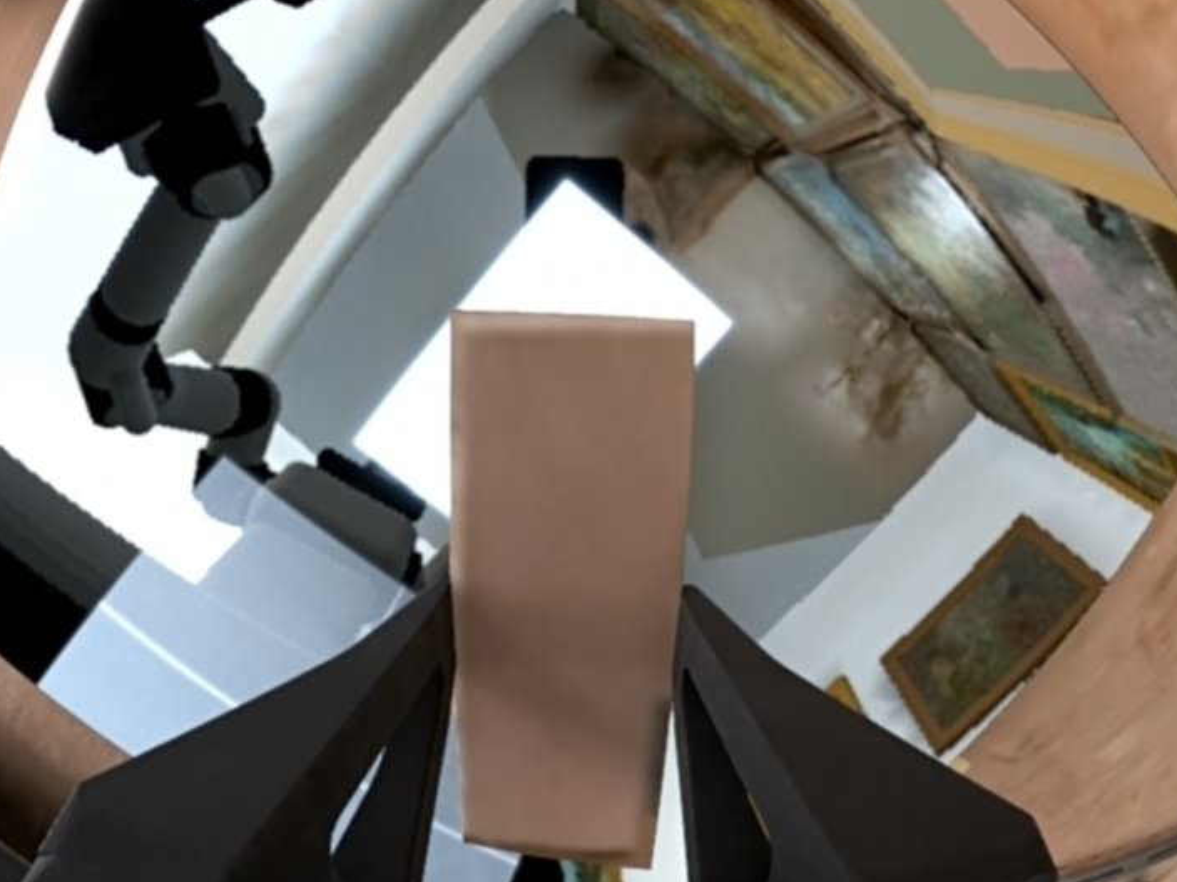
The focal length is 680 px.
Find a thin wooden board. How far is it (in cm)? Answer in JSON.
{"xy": [554, 777], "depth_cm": 12.0}
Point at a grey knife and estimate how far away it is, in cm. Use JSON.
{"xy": [1144, 857], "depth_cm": 20.2}
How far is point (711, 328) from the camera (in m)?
0.14
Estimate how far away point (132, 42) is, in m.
0.13
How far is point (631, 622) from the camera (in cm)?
11.0
